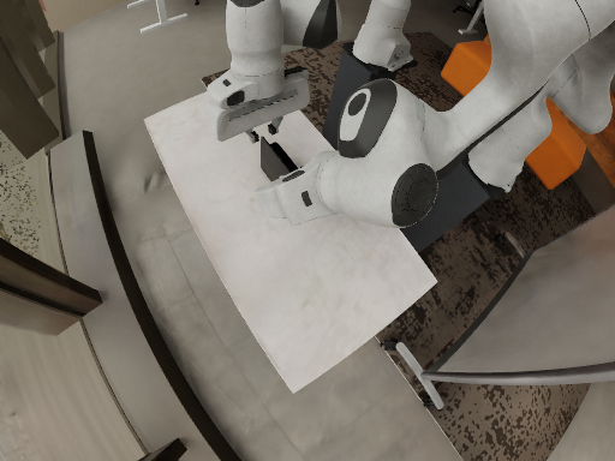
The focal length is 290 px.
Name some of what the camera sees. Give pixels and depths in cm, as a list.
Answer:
- whiteboard [573, 312]: 60.1 cm

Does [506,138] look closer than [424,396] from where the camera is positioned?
Yes

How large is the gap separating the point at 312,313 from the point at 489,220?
1624 millimetres

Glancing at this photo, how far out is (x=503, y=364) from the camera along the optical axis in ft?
2.325

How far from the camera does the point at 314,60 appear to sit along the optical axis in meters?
2.052

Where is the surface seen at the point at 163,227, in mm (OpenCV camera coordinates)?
(-733, -15, 1366)

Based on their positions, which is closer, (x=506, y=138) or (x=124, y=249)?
(x=506, y=138)

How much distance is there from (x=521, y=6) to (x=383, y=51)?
68.4 centimetres

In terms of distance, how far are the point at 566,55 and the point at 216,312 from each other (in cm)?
137.5

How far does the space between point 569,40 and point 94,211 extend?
1782 mm

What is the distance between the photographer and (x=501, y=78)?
9.88 inches

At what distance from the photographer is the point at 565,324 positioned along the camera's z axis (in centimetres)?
59.6

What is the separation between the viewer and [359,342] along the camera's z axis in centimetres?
54.4

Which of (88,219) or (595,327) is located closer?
(595,327)

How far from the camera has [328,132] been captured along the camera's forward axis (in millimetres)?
1163

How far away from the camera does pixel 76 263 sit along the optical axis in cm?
114.2

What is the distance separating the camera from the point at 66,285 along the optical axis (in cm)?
84.0

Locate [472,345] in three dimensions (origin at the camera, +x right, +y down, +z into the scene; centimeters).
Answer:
(69.1, 48.0, 101.8)
